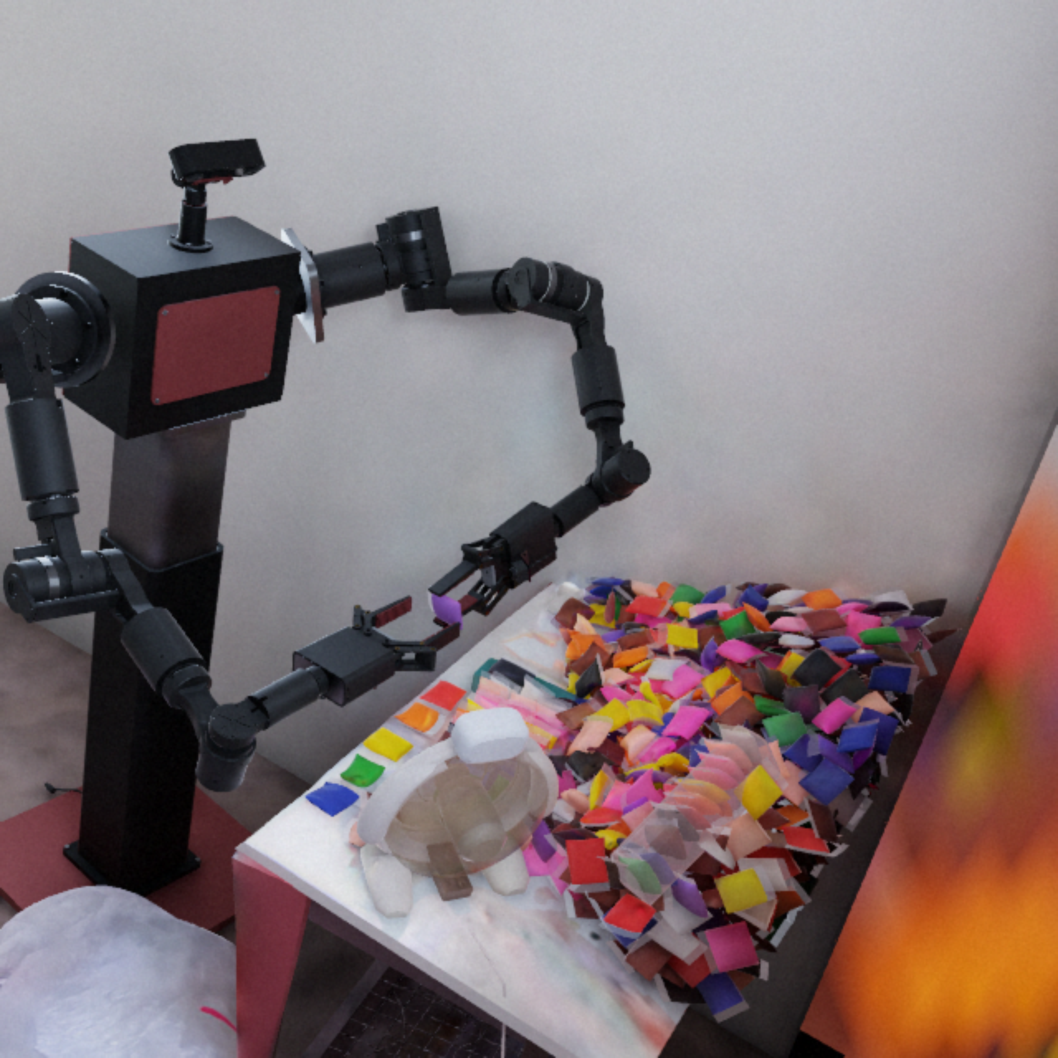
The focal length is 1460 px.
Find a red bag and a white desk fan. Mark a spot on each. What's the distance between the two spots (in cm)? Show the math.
Red bag: pixel (629, 913), depth ~ 180.1 cm
White desk fan: pixel (430, 804), depth ~ 177.6 cm
Difference across the image ~ 28.1 cm
Depth difference = 180.1 - 177.6 = 2.5 cm
Total distance = sqrt(difference across the image**2 + depth difference**2) = sqrt(28.1**2 + 2.5**2) = 28.2 cm
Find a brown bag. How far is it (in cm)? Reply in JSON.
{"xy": [648, 959], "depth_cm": 182.6}
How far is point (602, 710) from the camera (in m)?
2.173
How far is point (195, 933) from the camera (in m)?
2.331
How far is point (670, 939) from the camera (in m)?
1.820
